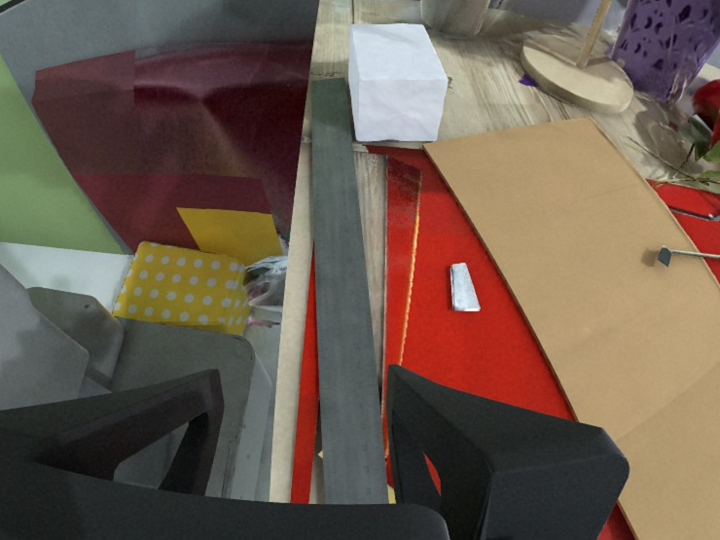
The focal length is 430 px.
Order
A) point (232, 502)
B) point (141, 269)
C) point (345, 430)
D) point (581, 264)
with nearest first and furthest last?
point (232, 502), point (345, 430), point (581, 264), point (141, 269)

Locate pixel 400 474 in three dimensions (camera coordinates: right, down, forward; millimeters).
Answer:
(10, 49, 93)

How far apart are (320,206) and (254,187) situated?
1.731 feet

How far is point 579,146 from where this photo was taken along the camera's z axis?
0.292 metres

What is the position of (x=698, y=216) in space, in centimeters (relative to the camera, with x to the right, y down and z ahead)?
(27.3, -4.1, 26.6)

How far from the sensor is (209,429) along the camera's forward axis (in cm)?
10.5

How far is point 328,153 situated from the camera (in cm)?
27.7

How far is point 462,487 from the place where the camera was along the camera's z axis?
4.8 centimetres

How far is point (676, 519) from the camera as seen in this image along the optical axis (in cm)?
14.6

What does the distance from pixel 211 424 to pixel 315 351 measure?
10.2 cm

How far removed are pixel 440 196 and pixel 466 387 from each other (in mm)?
122

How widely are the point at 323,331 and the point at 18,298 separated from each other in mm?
283

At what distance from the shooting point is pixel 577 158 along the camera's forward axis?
0.284 metres

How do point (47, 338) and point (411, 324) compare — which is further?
point (47, 338)

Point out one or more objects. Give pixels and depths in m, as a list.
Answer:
- steel ruler (343,398): 0.191 m
- white block (390,77): 0.245 m
- round wooden stand (585,73): 0.343 m

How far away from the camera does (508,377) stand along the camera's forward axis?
0.662 ft

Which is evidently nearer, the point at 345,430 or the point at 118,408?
the point at 118,408

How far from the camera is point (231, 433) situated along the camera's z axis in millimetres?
658
